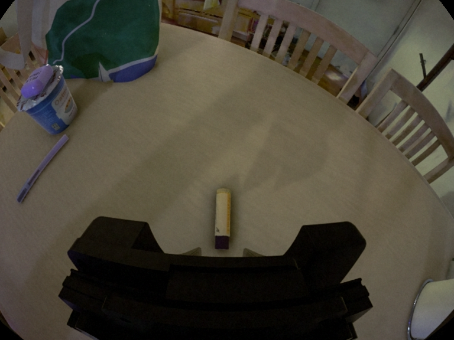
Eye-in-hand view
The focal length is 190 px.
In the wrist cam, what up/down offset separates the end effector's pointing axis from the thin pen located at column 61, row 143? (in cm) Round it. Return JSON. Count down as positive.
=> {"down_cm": -8}
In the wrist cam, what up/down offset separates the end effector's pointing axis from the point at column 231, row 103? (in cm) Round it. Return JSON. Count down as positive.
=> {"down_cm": -10}
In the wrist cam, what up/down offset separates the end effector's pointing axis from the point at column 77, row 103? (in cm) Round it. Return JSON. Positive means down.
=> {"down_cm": -13}
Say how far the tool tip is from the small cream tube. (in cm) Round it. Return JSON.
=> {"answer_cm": 5}
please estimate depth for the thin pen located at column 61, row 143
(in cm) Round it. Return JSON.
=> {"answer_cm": 21}
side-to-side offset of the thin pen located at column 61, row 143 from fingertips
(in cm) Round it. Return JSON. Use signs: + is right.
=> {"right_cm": -25}
